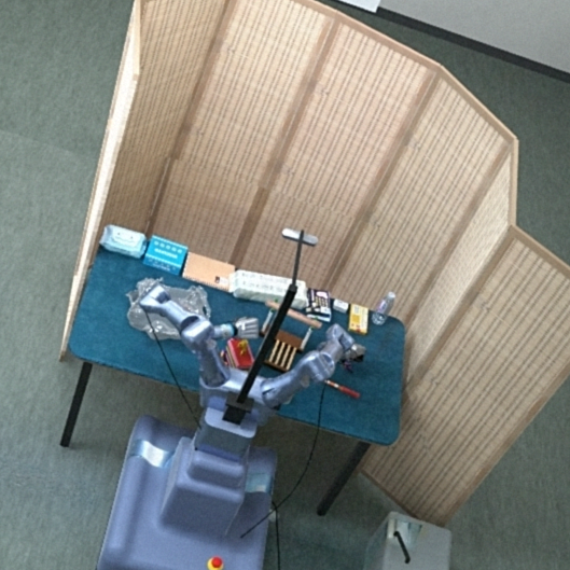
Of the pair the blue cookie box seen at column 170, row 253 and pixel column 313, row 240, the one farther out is the blue cookie box seen at column 170, row 253.
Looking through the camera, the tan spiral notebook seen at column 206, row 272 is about 15.4 feet away.
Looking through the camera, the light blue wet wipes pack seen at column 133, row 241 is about 15.1 feet away.
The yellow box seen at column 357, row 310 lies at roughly 15.8 feet from the camera.
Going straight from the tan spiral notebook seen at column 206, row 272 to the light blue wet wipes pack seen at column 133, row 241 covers 1.1 feet.
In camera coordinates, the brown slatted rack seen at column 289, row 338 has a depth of 15.0 feet.
